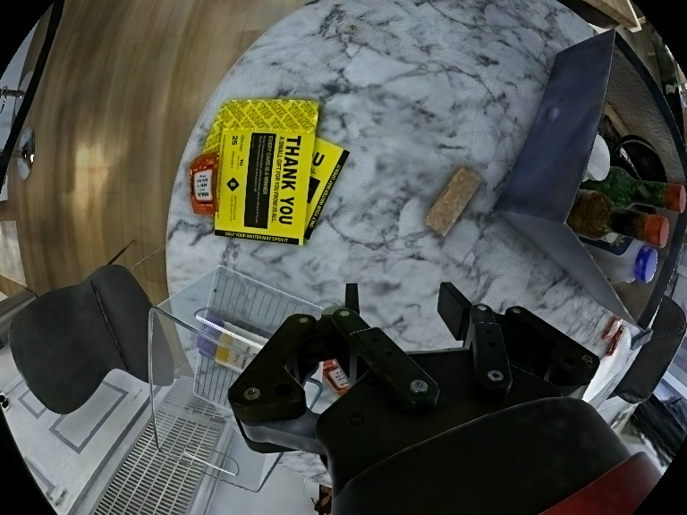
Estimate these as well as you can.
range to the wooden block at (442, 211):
0.257m
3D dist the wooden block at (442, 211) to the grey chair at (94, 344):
1.193m
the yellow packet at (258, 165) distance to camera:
0.255m
